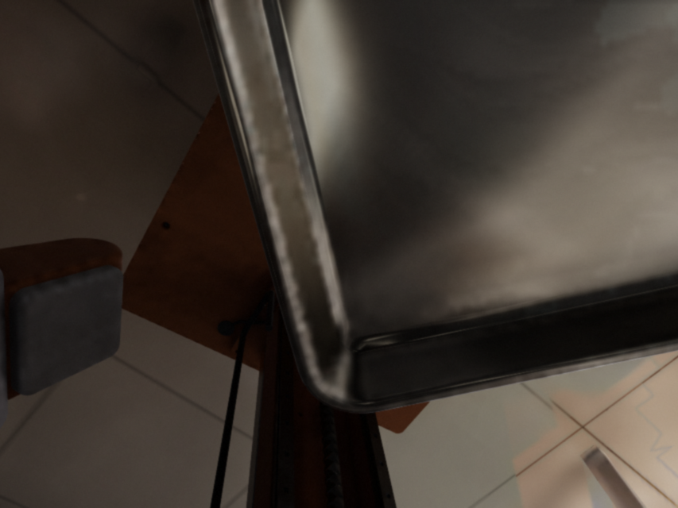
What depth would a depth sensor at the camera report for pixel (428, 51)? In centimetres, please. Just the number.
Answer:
18.0
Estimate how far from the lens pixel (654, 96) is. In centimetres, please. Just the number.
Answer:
19.5
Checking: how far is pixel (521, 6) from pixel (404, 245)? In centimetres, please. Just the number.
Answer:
10.2
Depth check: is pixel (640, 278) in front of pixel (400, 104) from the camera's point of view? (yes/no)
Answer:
No.
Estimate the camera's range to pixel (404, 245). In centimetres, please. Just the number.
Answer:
21.2
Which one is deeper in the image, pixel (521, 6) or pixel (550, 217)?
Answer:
pixel (550, 217)
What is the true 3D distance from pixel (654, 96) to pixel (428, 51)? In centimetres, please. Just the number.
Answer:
9.6
